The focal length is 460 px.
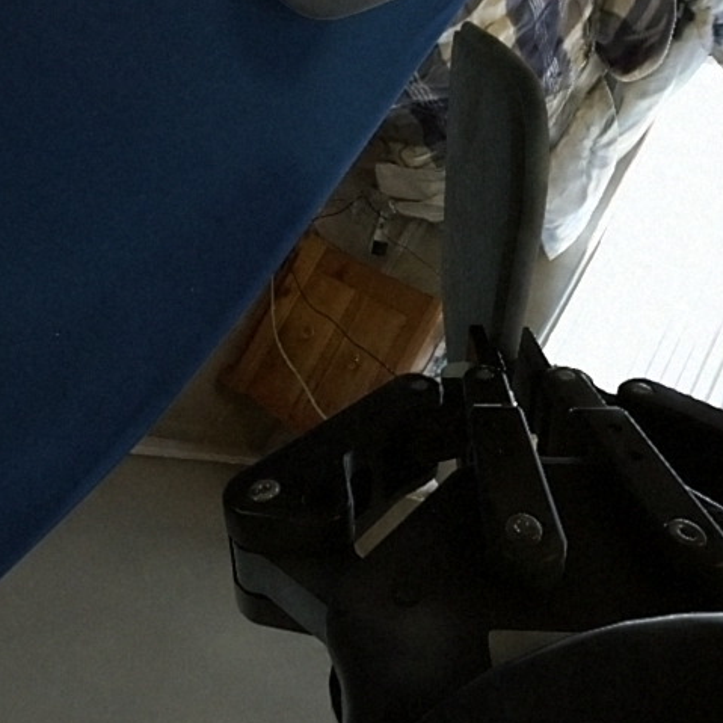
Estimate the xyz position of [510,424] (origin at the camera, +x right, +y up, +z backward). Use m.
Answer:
(0.032, -0.012, -0.095)

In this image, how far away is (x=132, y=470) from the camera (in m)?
1.38

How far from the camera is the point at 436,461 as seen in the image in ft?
0.41

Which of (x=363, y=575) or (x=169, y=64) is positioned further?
(x=169, y=64)

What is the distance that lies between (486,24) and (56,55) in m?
0.79

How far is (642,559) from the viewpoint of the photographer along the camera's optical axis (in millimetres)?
73

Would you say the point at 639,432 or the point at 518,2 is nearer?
the point at 639,432

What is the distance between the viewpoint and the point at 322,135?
15.01 inches

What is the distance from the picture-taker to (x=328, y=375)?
1418mm

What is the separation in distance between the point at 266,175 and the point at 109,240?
4.83 inches

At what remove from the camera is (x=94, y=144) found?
0.919 ft

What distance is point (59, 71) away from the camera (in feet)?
0.83

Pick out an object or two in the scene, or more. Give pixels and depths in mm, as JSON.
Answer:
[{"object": "white pillow", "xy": [593, 138], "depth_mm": 1073}]

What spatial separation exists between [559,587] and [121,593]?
1.05 meters

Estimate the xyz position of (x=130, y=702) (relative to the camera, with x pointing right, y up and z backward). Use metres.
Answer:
(-0.309, -0.458, -0.785)

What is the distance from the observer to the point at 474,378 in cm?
12.1

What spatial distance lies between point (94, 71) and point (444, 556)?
0.32 meters

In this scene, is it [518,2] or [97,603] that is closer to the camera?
[518,2]
